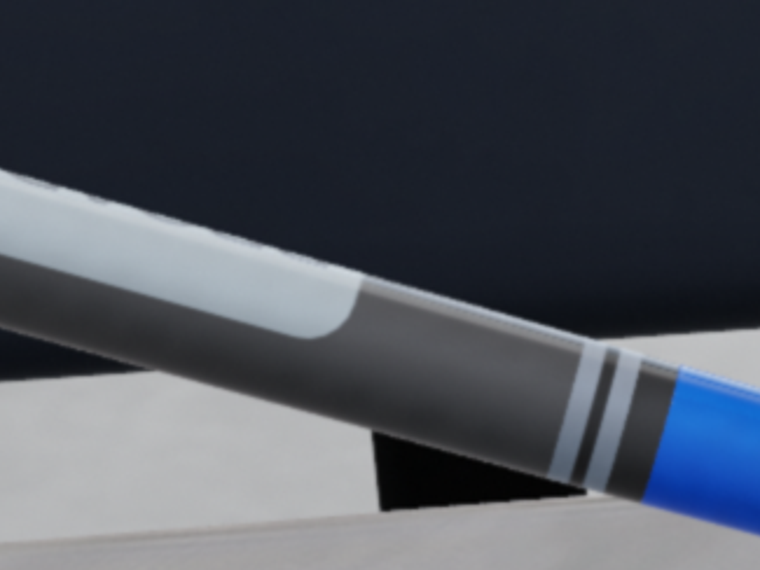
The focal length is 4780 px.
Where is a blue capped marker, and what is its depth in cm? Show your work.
Pixel: (15, 248)
Edges: (200, 382), (241, 238)
Apparent size = √((241 - 200)² + (382 - 238)²) = 150 px
True size ≈ 1.4 cm
Distance from the camera = focal length × true size / apparent size = 4780 × 1.4 / 150 = 44.6 cm
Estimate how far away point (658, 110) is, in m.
1.248
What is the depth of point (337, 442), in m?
2.308
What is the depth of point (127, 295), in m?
0.459
